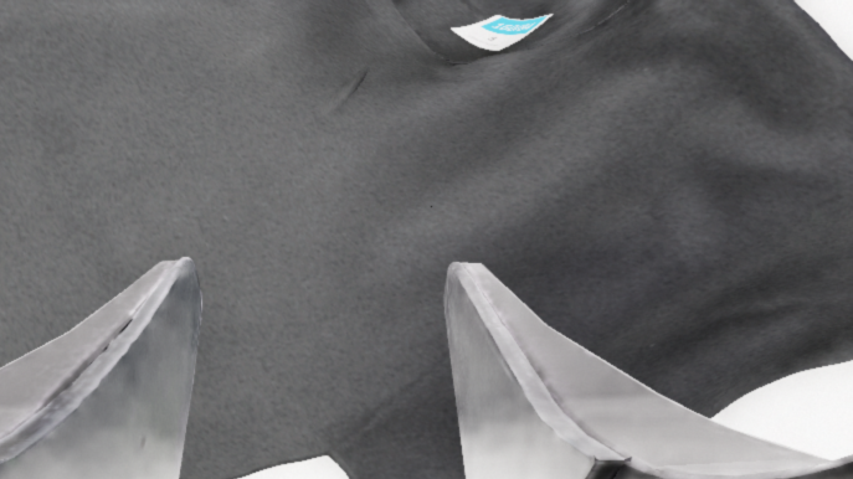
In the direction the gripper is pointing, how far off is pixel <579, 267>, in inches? ~2.1 inches
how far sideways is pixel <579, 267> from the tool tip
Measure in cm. 6.9 centimeters to the right
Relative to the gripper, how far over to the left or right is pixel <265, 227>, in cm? 2.1 centimeters to the left
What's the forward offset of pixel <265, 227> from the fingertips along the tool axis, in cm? ~6.3 centimeters
